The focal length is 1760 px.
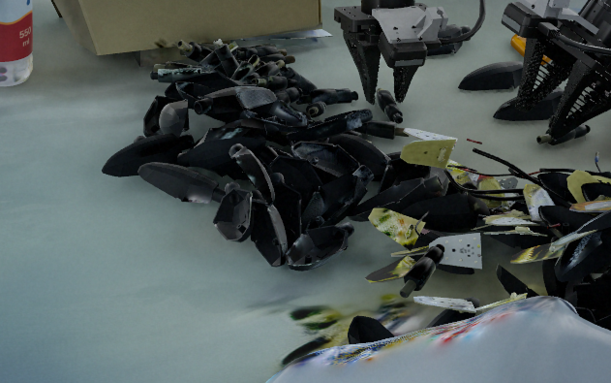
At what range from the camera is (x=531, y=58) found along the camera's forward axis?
1745 millimetres

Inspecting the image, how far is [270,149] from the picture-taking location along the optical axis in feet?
5.62

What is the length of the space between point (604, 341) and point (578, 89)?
42.7 cm

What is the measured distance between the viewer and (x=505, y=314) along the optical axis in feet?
4.28

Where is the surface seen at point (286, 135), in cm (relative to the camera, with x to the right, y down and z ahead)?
(-2.0, -5.8, 180.6)

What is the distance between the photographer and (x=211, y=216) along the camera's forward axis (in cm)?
170.3

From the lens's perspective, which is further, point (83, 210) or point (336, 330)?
point (83, 210)

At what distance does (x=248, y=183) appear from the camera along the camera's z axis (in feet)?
5.79

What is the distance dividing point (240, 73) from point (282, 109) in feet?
0.32

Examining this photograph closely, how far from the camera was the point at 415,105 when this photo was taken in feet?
6.37

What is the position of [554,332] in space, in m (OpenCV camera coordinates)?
(0.185, 0.105, 1.311)

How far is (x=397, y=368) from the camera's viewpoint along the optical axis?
1310mm

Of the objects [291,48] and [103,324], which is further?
[291,48]

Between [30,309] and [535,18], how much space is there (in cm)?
54.7

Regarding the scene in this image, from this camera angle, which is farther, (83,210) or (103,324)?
(83,210)

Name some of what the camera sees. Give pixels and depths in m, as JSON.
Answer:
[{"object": "connector sleeve", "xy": [387, 104], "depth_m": 1.905}, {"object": "black housing", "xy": [313, 246], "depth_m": 1.655}, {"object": "lamp housing", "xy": [349, 190], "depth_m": 1.705}]

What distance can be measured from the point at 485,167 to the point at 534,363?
556 mm

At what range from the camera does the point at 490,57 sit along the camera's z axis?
6.765 ft
